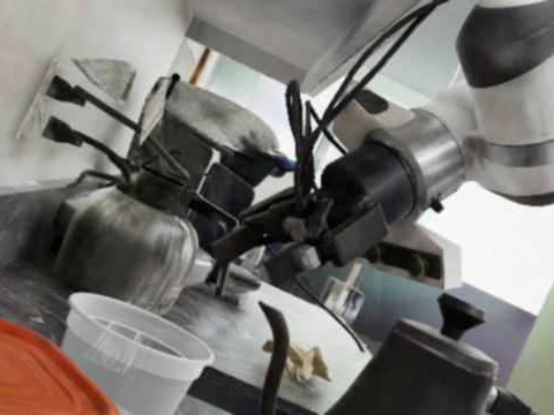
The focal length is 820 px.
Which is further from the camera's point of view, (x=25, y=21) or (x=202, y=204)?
(x=202, y=204)

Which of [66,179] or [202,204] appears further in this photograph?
[66,179]

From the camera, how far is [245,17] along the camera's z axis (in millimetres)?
1639

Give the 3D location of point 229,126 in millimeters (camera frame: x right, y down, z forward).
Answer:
(-85, -144, 1456)

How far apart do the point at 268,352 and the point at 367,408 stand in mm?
562

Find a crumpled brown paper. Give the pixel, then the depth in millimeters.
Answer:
(298, 357), 1064 millimeters

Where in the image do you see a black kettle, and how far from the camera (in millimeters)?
(464,314), 573 millimeters

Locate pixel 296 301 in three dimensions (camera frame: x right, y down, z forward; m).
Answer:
(0.044, 0.218, 1.895)

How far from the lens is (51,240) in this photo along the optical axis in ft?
3.96

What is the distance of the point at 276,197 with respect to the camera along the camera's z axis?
0.75 m

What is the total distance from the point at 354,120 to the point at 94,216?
38.7cm

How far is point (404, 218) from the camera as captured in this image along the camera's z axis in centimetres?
74.9

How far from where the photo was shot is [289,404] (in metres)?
0.94

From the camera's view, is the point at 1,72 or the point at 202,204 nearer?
the point at 1,72

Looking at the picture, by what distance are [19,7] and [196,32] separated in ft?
4.15

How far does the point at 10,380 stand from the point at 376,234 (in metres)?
0.30

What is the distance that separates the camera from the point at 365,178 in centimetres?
68.6

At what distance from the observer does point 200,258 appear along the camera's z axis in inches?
47.32

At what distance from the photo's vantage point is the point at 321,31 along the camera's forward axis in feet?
4.75
